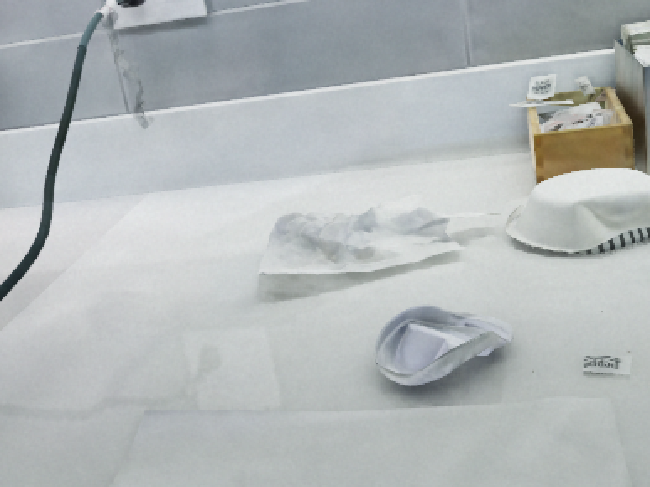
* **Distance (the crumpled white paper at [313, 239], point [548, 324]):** 26.1 cm
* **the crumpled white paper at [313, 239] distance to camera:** 86.0 cm
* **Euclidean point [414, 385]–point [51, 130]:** 72.5 cm
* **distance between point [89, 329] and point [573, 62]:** 59.5 cm
